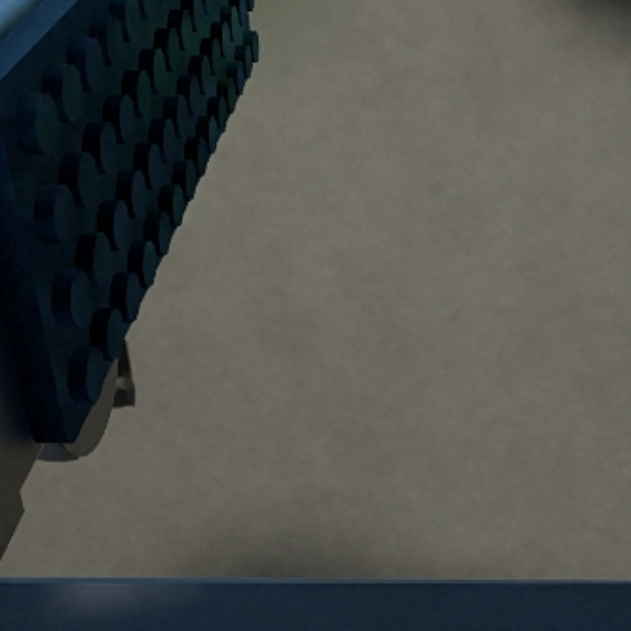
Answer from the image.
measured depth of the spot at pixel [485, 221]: 81.4 cm.
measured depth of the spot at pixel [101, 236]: 7.0 cm.
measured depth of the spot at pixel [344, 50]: 76.0 cm.
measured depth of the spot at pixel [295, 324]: 88.1 cm.
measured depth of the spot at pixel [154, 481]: 97.9 cm.
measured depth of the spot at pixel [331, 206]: 82.3 cm.
